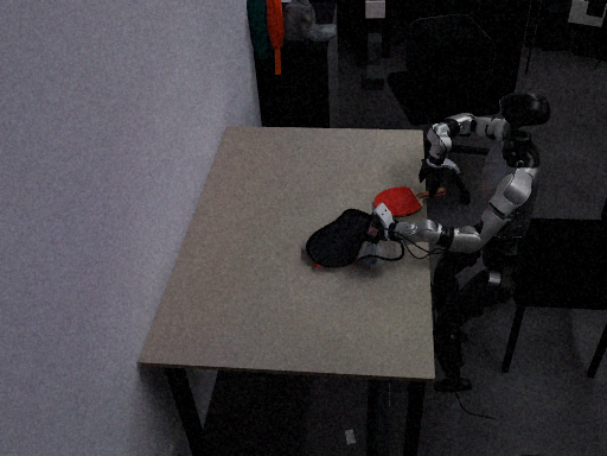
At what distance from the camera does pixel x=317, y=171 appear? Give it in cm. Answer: 235
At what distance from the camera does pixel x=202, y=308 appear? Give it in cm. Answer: 187
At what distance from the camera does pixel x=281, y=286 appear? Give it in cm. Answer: 192
